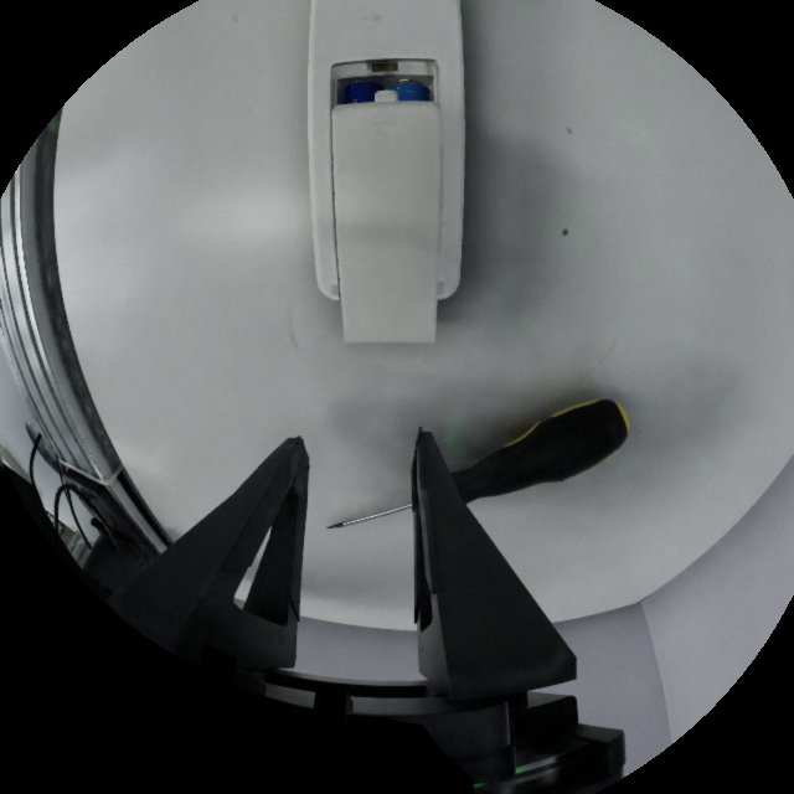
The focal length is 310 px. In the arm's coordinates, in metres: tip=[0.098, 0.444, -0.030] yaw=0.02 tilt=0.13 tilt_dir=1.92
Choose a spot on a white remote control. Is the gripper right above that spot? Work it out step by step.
White remote control: at (437, 61)
Spot straight below the gripper: (364, 415)
Offset right in the image ≈ 0.022 m
Offset up in the image ≈ 0.114 m
Image right, in the arm's axes = (cos(yaw), sin(yaw)) = (cos(0.02), sin(0.02)) = (1.000, 0.020)
Image up, in the arm's axes = (-sin(yaw), cos(yaw)) = (-0.020, 1.000)
Move = offset right × image right + offset up × image up = 0.022 × (1.000, 0.020) + 0.114 × (-0.020, 1.000) = (0.020, 0.114) m
New position = tip + move = (0.098, 0.444) + (0.020, 0.114) = (0.118, 0.558) m
Distance to move = √(0.020² + 0.114²) = 0.116 m
Lined up (within 0.02 m)? 0.116 ≥ 0.02, so no
